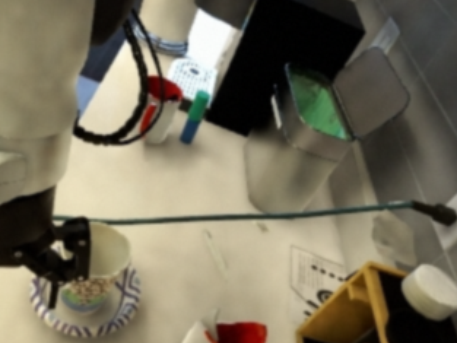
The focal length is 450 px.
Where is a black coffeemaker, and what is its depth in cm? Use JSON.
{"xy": [310, 13], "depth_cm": 89.2}
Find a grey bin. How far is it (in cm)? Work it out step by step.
Position in the image: (275, 164)
Opposite edges: (246, 184), (382, 51)
Apparent size = sqrt((382 - 246)**2 + (184 - 51)**2) = 190 px
True size ~ 37.3 cm
Depth = focal length * true size / apparent size = 450 * 37.3 / 190 = 88.3 cm
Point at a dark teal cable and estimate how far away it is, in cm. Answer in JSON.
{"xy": [314, 213], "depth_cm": 66.7}
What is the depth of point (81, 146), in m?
0.86
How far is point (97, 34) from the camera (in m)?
0.36
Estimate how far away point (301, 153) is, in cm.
81.4
